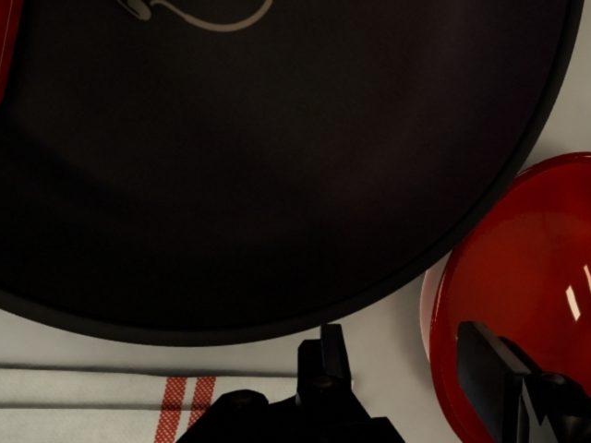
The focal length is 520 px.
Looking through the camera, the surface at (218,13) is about 0.228 meters away.
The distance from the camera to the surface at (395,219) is 0.244 meters.
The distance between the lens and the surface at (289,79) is 0.243 meters.
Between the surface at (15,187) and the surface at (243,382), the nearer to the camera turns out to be the surface at (15,187).
